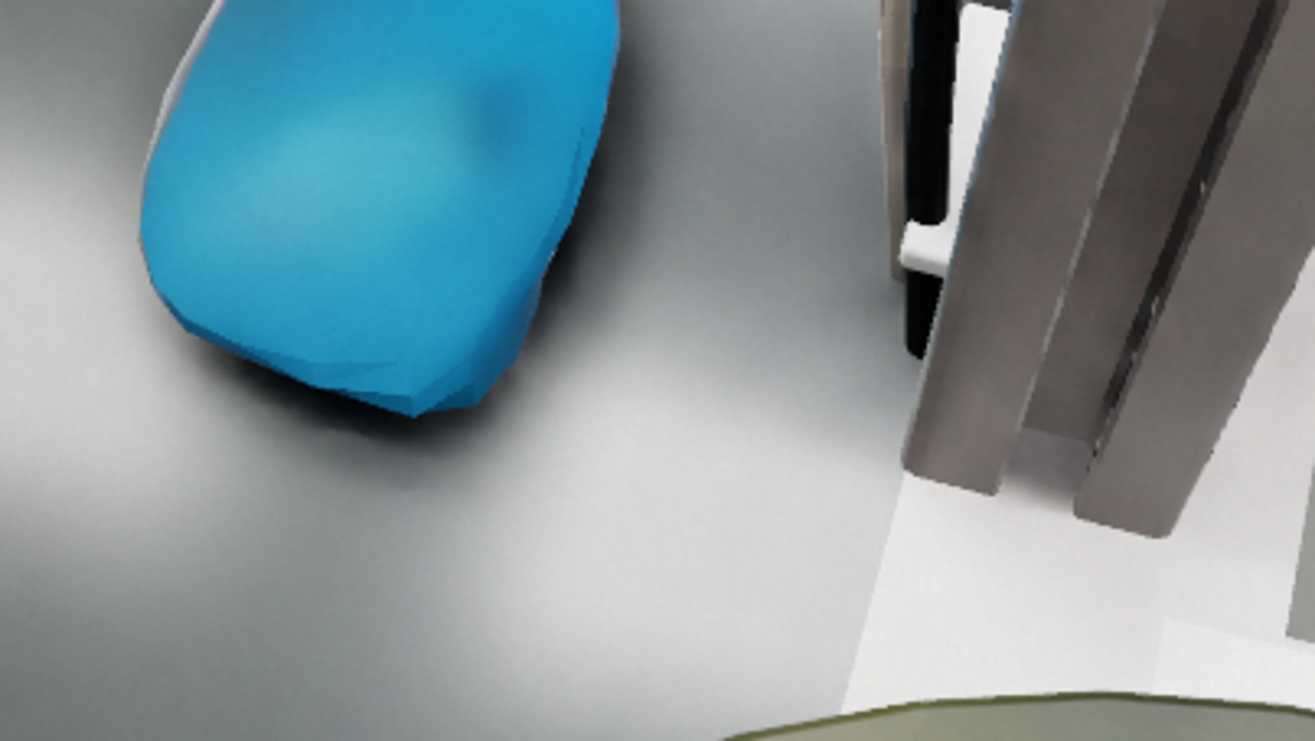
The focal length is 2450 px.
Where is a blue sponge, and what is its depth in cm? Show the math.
Location: (399, 181)
Edge pixels: (189, 46), (583, 183)
Size in the image = sqrt((583 - 189)**2 + (183 - 46)**2) = 417 px
Real size ~ 4.8 cm
Distance from the camera = focal length * real size / size in the image = 2450 * 4.8 / 417 = 28.2 cm
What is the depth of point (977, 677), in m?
0.249
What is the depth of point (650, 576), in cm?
25.3
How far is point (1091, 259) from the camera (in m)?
0.234
